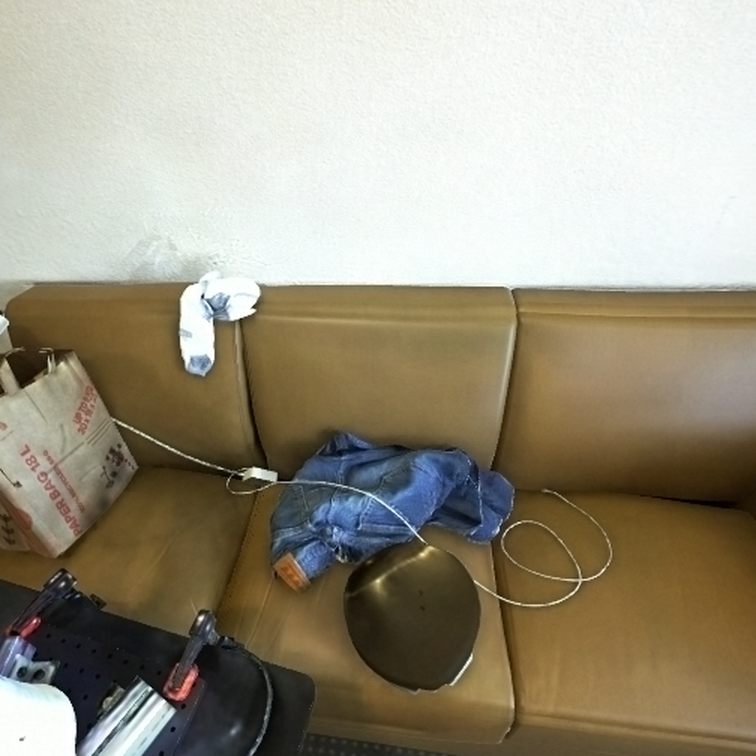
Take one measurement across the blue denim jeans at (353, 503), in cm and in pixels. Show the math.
True span: about 48.2 cm
Edge pixels: (268, 526), (482, 469)
Span in the image = sqrt((482 - 268)^2 + (526 - 469)^2) = 221 px
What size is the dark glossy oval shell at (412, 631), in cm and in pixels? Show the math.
True span: about 27.0 cm
Edge pixels: (412, 541), (412, 694)
Span in the image = 694 - 541 = 153 px
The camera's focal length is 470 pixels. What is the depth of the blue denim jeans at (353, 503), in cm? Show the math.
Depth = focal length * true span / span in the image = 470 * 48.2 / 221 = 102.5 cm
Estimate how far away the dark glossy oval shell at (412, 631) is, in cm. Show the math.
Depth = focal length * true span / span in the image = 470 * 27.0 / 153 = 82.9 cm
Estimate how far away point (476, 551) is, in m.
1.02
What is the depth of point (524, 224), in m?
0.93
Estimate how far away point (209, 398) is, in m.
1.10
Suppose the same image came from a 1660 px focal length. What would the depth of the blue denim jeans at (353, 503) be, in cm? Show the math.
Depth = focal length * true span / span in the image = 1660 * 48.2 / 221 = 362.0 cm
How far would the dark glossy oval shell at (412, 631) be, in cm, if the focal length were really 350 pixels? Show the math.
Depth = focal length * true span / span in the image = 350 * 27.0 / 153 = 61.8 cm
